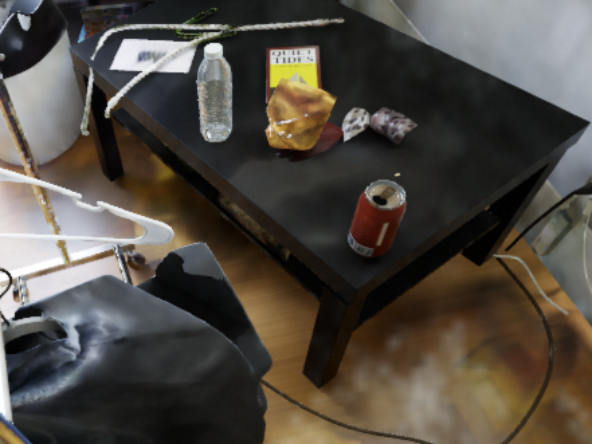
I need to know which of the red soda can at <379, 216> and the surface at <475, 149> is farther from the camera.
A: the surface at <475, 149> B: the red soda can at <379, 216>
A: the surface at <475, 149>

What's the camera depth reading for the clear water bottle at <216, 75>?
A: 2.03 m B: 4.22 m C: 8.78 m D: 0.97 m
D: 0.97 m

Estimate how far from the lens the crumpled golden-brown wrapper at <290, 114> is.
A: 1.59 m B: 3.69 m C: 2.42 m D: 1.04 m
D: 1.04 m

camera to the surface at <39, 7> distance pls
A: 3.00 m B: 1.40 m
B: 1.40 m

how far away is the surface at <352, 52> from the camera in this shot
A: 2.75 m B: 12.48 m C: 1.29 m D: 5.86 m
C: 1.29 m

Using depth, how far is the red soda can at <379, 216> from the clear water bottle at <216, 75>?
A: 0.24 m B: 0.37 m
B: 0.37 m

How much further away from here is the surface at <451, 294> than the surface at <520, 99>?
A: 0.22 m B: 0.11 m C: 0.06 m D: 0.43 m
A: 0.22 m

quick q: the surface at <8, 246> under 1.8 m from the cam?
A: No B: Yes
B: Yes

